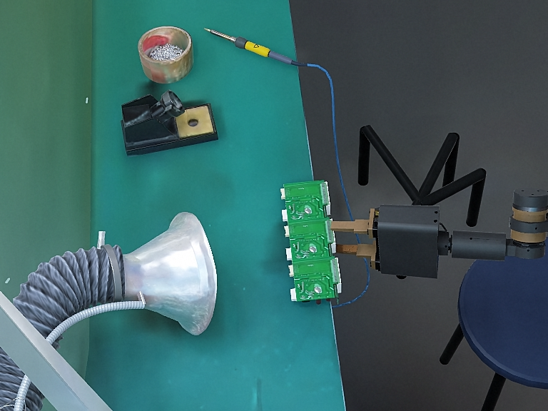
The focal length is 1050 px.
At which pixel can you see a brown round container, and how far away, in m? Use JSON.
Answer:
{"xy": [152, 38], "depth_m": 1.811}

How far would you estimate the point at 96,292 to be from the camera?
4.536 ft

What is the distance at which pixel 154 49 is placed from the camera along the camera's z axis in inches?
72.18

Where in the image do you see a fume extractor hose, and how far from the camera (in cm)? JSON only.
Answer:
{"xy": [108, 274], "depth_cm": 138.4}

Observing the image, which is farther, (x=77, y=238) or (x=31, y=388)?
(x=77, y=238)

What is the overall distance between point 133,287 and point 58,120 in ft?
1.60

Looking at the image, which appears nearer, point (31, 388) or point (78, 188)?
point (31, 388)

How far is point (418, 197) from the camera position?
7.450 feet

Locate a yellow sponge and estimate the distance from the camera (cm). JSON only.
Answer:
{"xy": [203, 115], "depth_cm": 173.5}

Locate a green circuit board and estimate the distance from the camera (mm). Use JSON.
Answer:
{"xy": [325, 276], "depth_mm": 1547}

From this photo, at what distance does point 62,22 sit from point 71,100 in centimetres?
18.9

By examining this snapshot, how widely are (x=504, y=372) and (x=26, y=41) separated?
1029mm

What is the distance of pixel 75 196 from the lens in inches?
66.65

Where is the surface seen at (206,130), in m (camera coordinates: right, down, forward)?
(-0.111, -0.123, 1.717)

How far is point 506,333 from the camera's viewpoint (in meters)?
1.83

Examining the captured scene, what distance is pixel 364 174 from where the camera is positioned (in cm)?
251.7

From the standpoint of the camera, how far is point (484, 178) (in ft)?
7.57

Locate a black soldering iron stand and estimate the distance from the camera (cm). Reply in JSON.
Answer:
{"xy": [145, 121], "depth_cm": 166.2}

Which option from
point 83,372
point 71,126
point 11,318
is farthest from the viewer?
point 71,126

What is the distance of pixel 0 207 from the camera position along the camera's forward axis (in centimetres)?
168.8

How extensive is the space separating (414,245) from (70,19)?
0.80 metres

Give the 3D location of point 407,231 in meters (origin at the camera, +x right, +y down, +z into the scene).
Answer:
(0.193, 0.038, 1.518)
